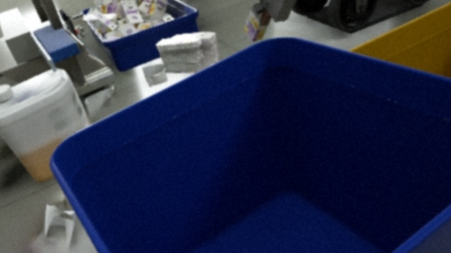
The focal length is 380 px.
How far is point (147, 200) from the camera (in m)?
0.67
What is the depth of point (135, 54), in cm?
159.3
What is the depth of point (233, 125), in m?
0.70
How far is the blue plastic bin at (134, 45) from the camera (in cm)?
170.4
